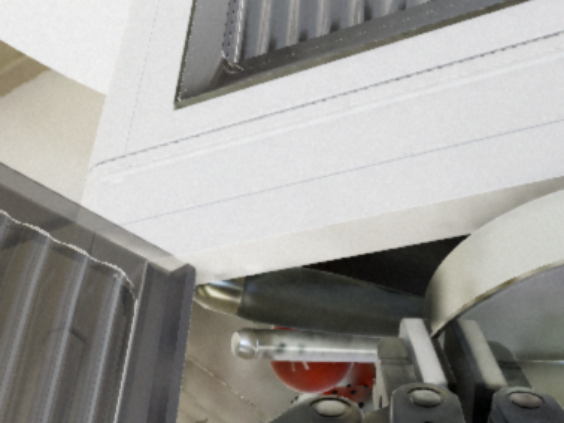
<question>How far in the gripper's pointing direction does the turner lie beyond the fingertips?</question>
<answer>64 mm more.</answer>
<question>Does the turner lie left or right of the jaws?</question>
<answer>The answer is left.</answer>
